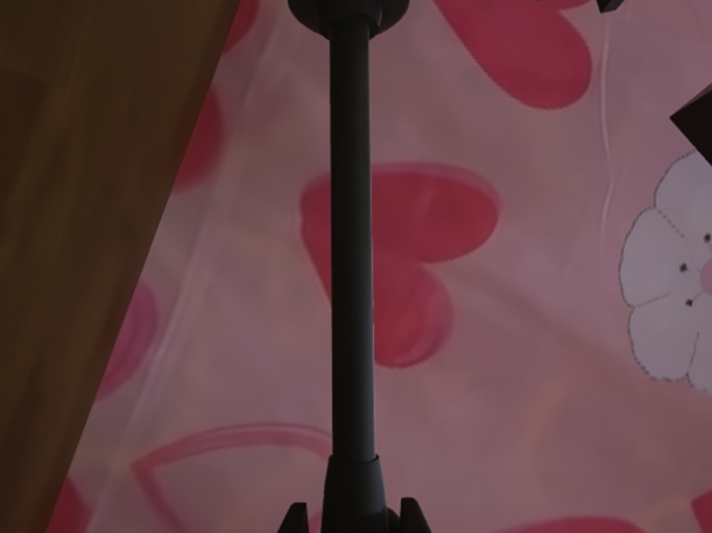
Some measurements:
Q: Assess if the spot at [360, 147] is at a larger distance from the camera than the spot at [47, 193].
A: No
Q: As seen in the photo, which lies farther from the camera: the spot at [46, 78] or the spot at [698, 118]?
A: The spot at [46, 78]
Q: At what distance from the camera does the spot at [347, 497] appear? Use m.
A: 0.101 m
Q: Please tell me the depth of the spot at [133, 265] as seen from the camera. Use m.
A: 0.346 m
